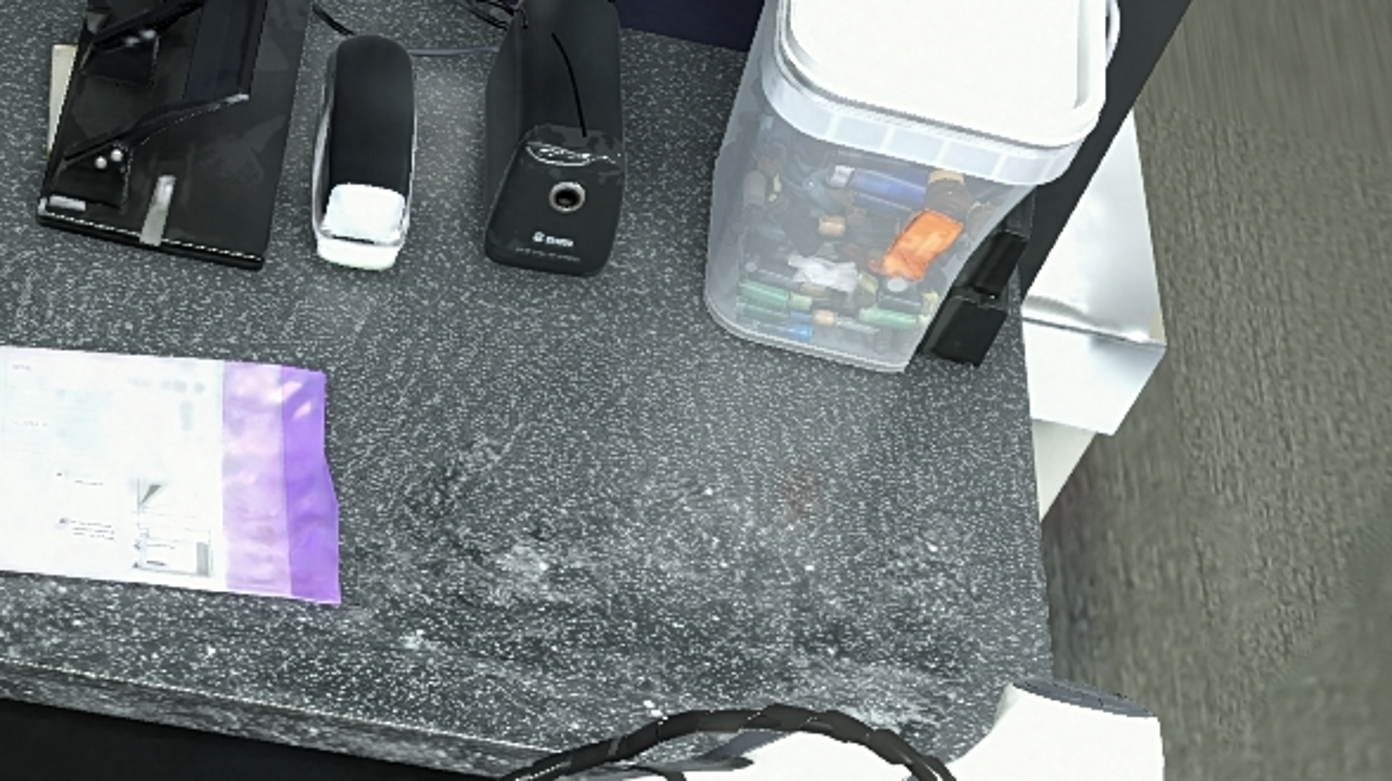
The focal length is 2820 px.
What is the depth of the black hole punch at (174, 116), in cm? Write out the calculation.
Actual span: about 15.4 cm
Opposite edges: (50, 94), (288, 137)
Span in the image = sqrt((288 - 50)^2 + (137 - 94)^2) = 242 px
Depth = focal length * actual span / span in the image = 2820 * 15.4 / 242 = 179.5 cm
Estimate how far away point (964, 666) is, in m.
1.714
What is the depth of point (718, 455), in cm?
176.6
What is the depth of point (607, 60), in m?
1.799
